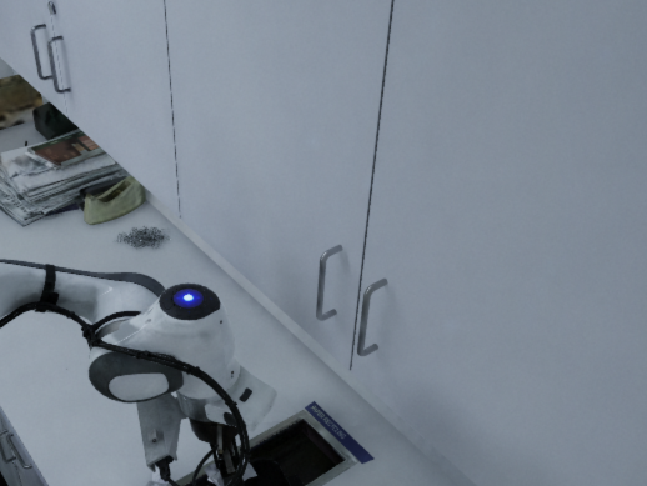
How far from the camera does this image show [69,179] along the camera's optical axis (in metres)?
1.99

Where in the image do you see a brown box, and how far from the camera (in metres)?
[1, 110], 2.308 metres

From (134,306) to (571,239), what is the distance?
543 millimetres

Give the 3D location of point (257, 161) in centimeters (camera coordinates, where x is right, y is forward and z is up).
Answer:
(-8.4, 95.6, 10.3)

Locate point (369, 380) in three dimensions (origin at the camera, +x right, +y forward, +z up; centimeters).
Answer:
(5.6, 92.8, -17.0)

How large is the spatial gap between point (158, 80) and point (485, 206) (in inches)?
23.91

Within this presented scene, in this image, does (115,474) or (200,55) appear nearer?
(200,55)

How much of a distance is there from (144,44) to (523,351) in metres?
0.71

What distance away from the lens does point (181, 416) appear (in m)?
0.97

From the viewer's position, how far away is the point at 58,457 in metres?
1.36

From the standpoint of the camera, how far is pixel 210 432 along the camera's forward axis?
0.98 m

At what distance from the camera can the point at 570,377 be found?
667 mm

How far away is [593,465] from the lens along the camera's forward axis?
0.68 m

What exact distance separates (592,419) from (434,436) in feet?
0.77

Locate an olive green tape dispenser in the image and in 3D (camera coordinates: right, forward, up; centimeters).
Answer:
(131, 186), at (-51.4, 199.6, 15.0)

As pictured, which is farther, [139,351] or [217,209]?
[217,209]

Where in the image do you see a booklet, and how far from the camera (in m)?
[56,151], 2.032 m

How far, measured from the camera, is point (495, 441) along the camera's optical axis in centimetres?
77.8

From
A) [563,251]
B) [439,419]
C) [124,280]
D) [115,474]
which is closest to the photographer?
[563,251]

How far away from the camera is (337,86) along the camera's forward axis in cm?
78.0
